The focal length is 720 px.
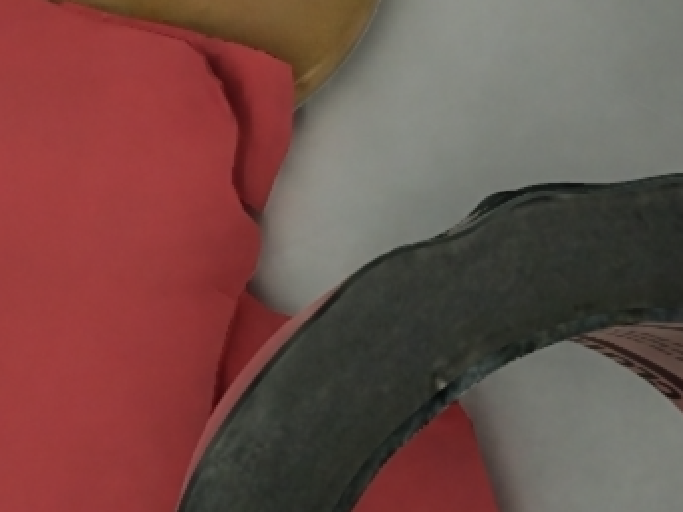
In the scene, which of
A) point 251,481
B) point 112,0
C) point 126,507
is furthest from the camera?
point 112,0

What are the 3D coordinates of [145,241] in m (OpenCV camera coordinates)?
(-0.053, -0.004, 0.189)

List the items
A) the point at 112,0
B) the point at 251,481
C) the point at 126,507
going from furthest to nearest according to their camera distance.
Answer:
the point at 112,0 > the point at 126,507 > the point at 251,481

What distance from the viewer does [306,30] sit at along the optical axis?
20.5 cm

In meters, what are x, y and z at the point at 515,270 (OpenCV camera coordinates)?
(0.016, 0.001, 0.071)

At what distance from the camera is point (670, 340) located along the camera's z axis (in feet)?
0.318

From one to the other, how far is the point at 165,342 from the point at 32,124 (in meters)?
0.069

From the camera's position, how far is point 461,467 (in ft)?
0.637

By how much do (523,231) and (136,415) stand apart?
135 mm

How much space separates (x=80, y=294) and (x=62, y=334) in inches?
0.43

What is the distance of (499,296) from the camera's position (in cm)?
7.1

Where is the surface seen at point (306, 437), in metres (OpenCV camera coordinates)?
(-0.003, 0.016, 0.066)

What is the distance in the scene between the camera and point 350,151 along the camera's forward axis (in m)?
0.216

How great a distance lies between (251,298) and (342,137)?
56 millimetres

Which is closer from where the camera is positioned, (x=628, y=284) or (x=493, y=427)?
(x=628, y=284)

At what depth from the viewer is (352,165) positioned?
21.5 centimetres

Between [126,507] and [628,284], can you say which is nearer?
[628,284]

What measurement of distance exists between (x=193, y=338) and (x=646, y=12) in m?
0.174

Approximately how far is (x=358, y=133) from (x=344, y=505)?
16.2 cm

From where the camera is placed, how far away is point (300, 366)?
0.067 metres

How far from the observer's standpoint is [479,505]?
19.4 cm

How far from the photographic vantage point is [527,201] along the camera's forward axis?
7.2 cm
